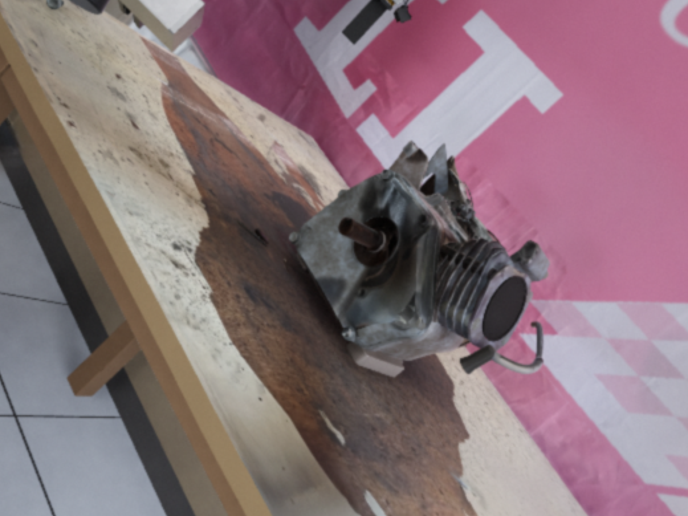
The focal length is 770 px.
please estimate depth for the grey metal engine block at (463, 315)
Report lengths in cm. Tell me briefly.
Its depth is about 76.4 centimeters.
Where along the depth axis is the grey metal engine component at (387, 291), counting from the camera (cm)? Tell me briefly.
80.0 centimeters.
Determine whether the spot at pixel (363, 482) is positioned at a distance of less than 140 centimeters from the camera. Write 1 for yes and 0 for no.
1
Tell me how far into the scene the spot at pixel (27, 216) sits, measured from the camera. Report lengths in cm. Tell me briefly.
The camera is 182.2 centimeters from the spot at pixel (27, 216).
